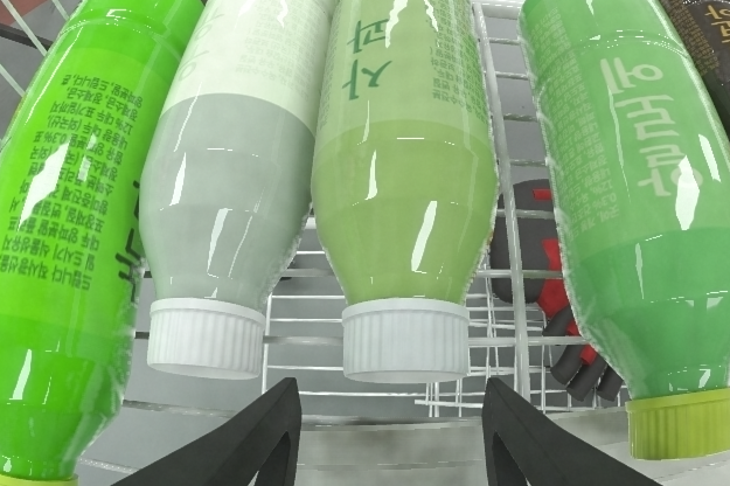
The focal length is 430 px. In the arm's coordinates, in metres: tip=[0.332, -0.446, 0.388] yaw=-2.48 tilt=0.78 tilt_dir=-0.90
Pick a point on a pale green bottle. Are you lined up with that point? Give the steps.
Pale green bottle: at (398, 106)
Spot straight below the gripper: (396, 412)
Offset right in the image ~ 0.001 m
Offset up in the image ~ 0.065 m
Image right, in the arm's axes = (cos(yaw), sin(yaw)) = (cos(-2.48), sin(-2.48)) = (-0.789, -0.614)
Image up, in the arm's axes = (-sin(yaw), cos(yaw)) = (0.614, -0.789)
Move = offset right * image right + offset up * image up = 0.001 * (-0.789, -0.614) + 0.065 * (0.614, -0.789) = (0.039, -0.052) m
New position = tip + move = (0.332, -0.446) + (0.039, -0.052) = (0.371, -0.498) m
Distance to move = sqrt(0.039**2 + (-0.052)**2) = 0.065 m
Lined up (within 0.02 m)? 0.065 >= 0.02, so no
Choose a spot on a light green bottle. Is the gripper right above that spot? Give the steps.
Light green bottle: at (614, 68)
Spot straight below the gripper: (396, 412)
Offset right in the image ~ 0.062 m
Offset up in the image ~ 0.082 m
Image right, in the arm's axes = (cos(yaw), sin(yaw)) = (cos(-2.48), sin(-2.48)) = (-0.789, -0.614)
Image up, in the arm's axes = (-sin(yaw), cos(yaw)) = (0.614, -0.789)
Move = offset right * image right + offset up * image up = 0.062 * (-0.789, -0.614) + 0.082 * (0.614, -0.789) = (0.001, -0.103) m
New position = tip + move = (0.332, -0.446) + (0.001, -0.103) = (0.333, -0.549) m
Distance to move = sqrt(0.001**2 + (-0.103)**2) = 0.103 m
Lined up (within 0.02 m)? 0.103 >= 0.02, so no
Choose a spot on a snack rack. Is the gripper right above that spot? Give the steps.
Snack rack: at (506, 8)
Spot straight below the gripper: (396, 412)
Offset right in the image ~ 0.056 m
Offset up in the image ~ 0.187 m
Image right, in the arm's axes = (cos(yaw), sin(yaw)) = (cos(-2.48), sin(-2.48)) = (-0.789, -0.614)
Image up, in the arm's axes = (-sin(yaw), cos(yaw)) = (0.614, -0.789)
Move = offset right * image right + offset up * image up = 0.056 * (-0.789, -0.614) + 0.187 * (0.614, -0.789) = (0.071, -0.182) m
New position = tip + move = (0.332, -0.446) + (0.071, -0.182) = (0.403, -0.628) m
Distance to move = sqrt(0.071**2 + (-0.182)**2) = 0.195 m
Lined up (within 0.02 m)? 0.195 >= 0.02, so no
